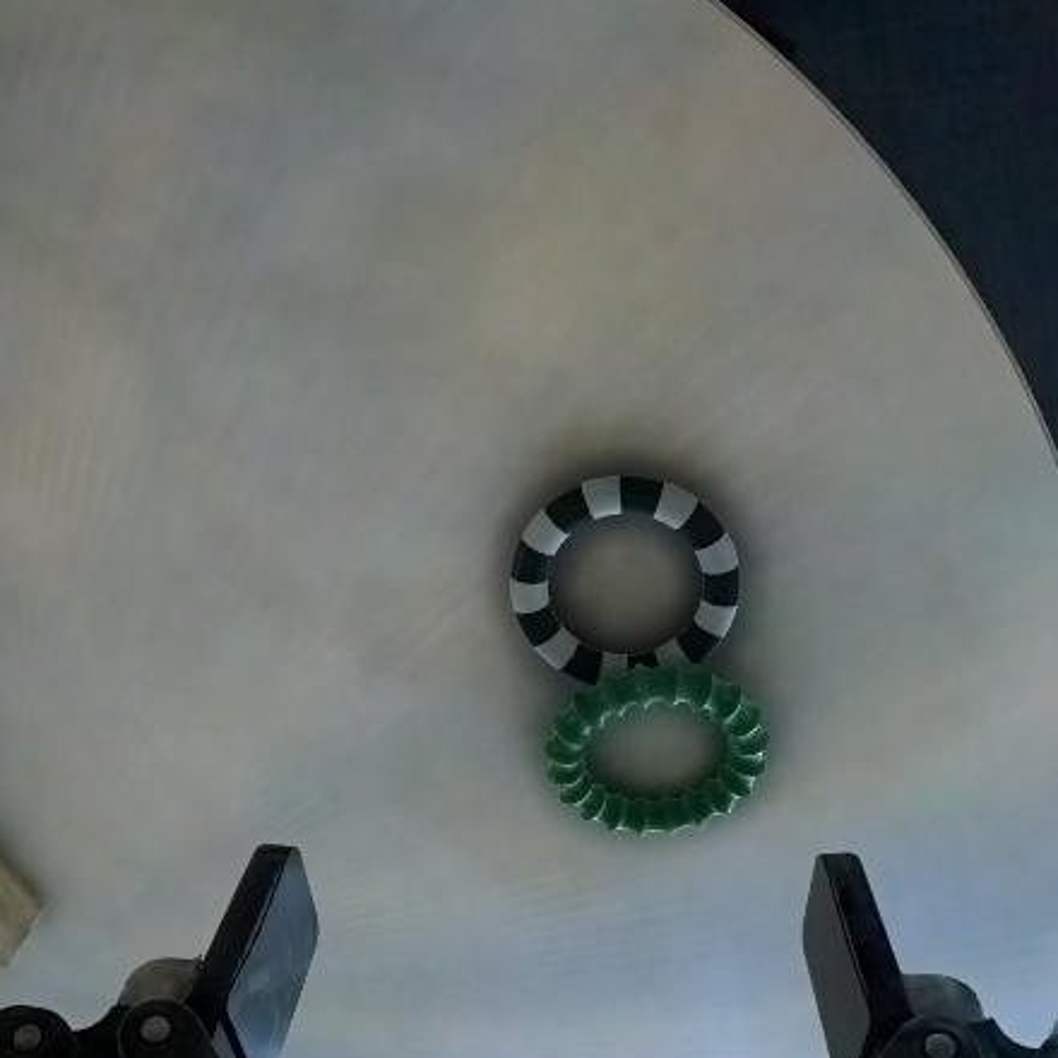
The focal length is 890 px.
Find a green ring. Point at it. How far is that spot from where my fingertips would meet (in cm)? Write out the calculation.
Where the fingertips would meet: pixel (557, 848), depth ≈ 15.3 cm
Green ring: pixel (640, 686), depth ≈ 23.1 cm
Ahead = object depth - fingertip depth = 23.1 - 15.3 = 7.8 cm
Right of the fingertips ≈ 1.9 cm
Down from the fingertips ≈ -1.8 cm
Straight-line distance = √(ahead² + right² + down²) = √(7.8² + 1.9² + (-1.8)²) = 8.2 cm
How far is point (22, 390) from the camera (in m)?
0.225
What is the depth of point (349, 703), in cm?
25.8
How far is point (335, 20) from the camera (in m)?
0.190
